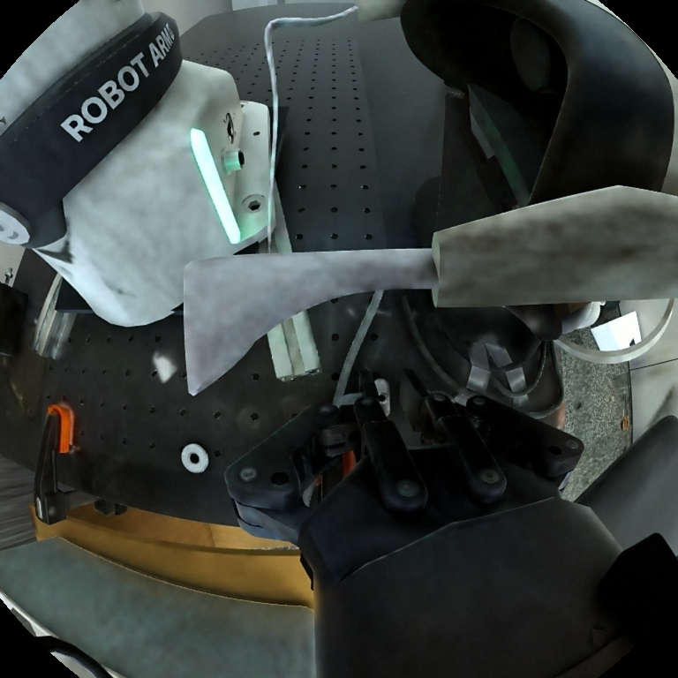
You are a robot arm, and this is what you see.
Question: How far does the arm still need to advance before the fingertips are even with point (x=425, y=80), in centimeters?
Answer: 23.3 cm.

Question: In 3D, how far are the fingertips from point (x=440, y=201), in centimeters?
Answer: 13.8 cm.

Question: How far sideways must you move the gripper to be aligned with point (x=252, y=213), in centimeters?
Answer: 8.2 cm to the left.

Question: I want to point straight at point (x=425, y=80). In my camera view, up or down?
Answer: Up.

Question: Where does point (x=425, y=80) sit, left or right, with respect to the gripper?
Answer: Right.

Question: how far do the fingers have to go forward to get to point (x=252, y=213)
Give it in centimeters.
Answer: 3.2 cm.

